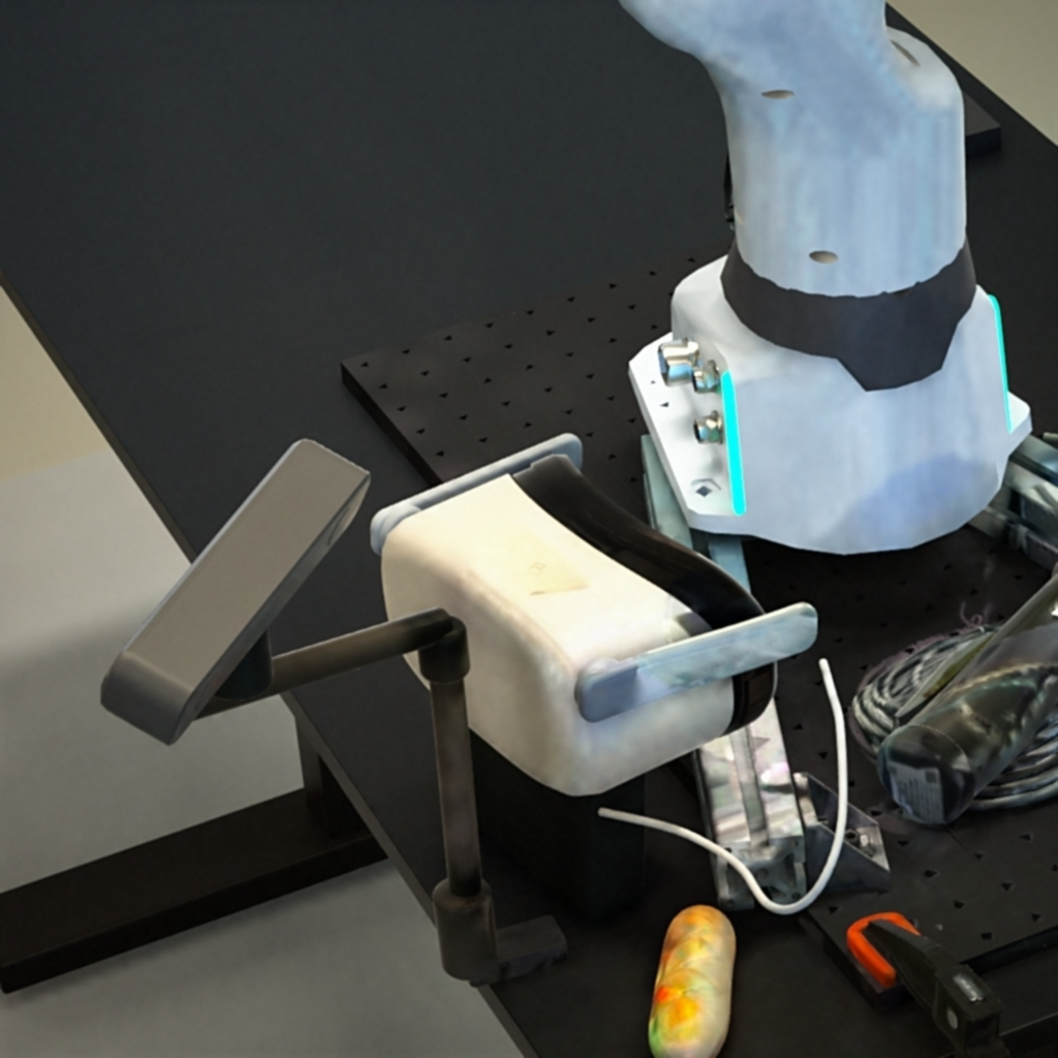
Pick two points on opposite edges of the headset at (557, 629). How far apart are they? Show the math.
Real size ≈ 12.3 cm
Edges: (481, 736), (638, 518)
Size in the image = √((638 - 481)² + (736 - 518)²) = 269 px
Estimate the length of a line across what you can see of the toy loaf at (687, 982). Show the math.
Real size ≈ 3.3 cm
Edges: (657, 978), (731, 988)
Size in the image = √((731 - 657)² + (988 - 978)²) = 75 px
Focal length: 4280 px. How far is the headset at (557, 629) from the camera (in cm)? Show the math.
Depth = focal length × real size / size in the image = 4280 × 12.3 / 269 = 195.7 cm
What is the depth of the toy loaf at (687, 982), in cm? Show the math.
Depth = focal length × real size / size in the image = 4280 × 3.3 / 75 = 188.3 cm
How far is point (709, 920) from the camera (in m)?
1.92
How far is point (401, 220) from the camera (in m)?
2.48
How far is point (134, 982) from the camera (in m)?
3.07
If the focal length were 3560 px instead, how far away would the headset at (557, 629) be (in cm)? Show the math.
Depth = focal length × real size / size in the image = 3560 × 12.3 / 269 = 162.8 cm
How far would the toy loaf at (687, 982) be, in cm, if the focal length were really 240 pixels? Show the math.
Depth = focal length × real size / size in the image = 240 × 3.3 / 75 = 10.6 cm
